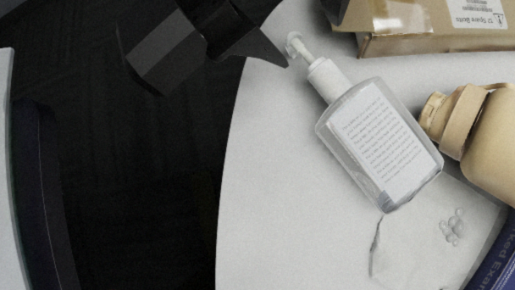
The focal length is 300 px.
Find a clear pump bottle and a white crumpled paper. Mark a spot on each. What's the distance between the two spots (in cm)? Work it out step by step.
Clear pump bottle: pixel (390, 153), depth ~ 22.0 cm
White crumpled paper: pixel (423, 234), depth ~ 23.8 cm
Difference across the image ~ 9.5 cm
Depth difference = 23.8 - 22.0 = 1.8 cm
Straight-line distance = sqrt(difference across the image**2 + depth difference**2) = sqrt(9.5**2 + 1.8**2) = 9.7 cm
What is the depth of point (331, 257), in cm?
24.4
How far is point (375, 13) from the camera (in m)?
0.241
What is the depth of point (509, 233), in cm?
21.2
